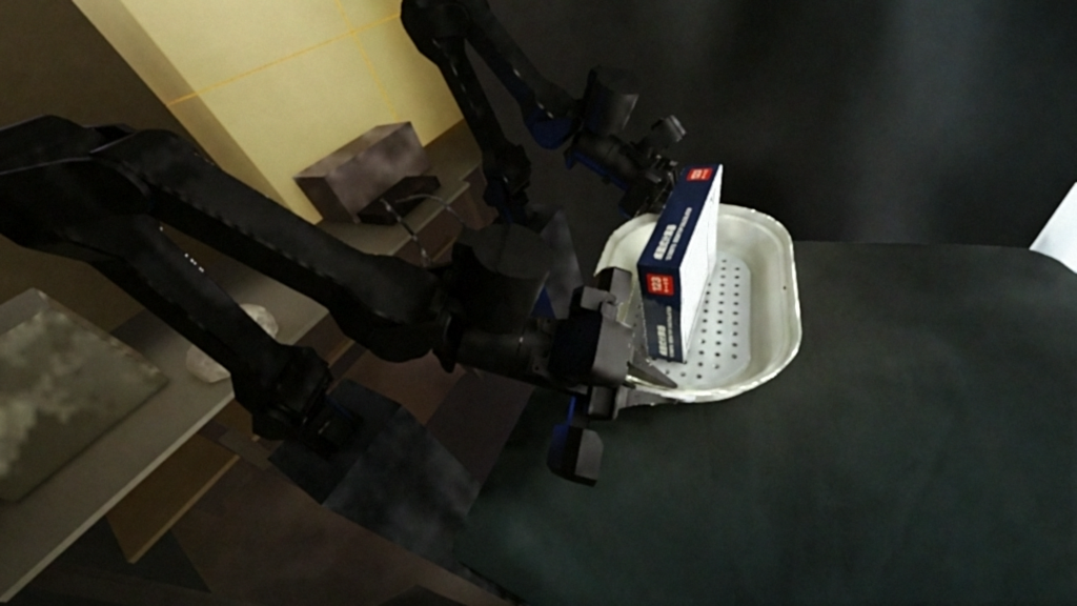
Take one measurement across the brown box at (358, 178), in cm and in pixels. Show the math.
Physical size: about 40.8 cm
Edges: (313, 206), (420, 142)
Size in pixels = sqrt((420 - 313)^2 + (206 - 142)^2) = 125 px
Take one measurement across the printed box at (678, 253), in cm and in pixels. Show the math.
Physical size: about 21.4 cm
Edges: (647, 352), (706, 165)
Size in pixels = sqrt((706 - 647)^2 + (352 - 165)^2) = 196 px
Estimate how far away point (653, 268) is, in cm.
32.0
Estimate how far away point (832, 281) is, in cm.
45.3
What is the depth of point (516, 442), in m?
0.415
